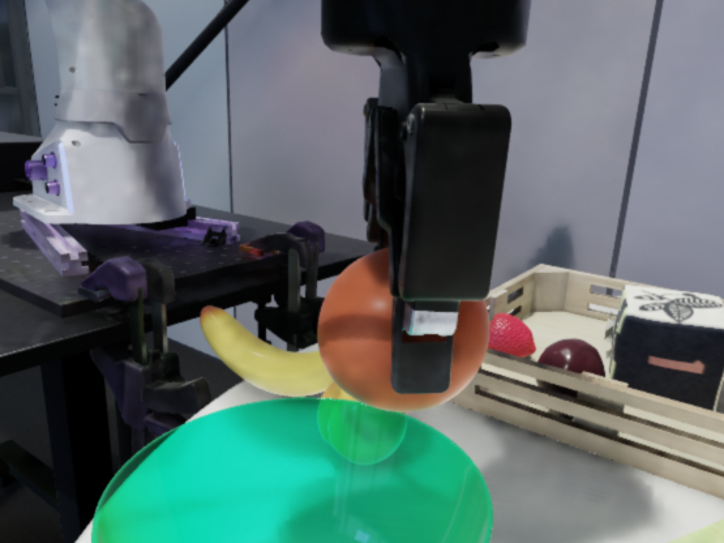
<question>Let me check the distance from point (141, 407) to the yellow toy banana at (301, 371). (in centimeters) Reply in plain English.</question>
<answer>Taking depth into account, point (141, 407) and the yellow toy banana at (301, 371) are 18.1 centimetres apart.</answer>
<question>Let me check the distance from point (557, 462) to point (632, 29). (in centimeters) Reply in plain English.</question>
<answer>Taking depth into account, point (557, 462) and point (632, 29) are 109.5 centimetres apart.</answer>
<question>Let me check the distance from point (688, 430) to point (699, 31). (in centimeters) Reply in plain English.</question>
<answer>Taking depth into account, point (688, 430) and point (699, 31) are 98.9 centimetres apart.</answer>
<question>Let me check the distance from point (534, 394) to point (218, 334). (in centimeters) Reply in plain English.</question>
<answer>Taking depth into account, point (534, 394) and point (218, 334) are 25.8 centimetres apart.</answer>
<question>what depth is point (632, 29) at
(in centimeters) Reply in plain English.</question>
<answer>The z-distance from the camera to point (632, 29) is 122.6 centimetres.</answer>
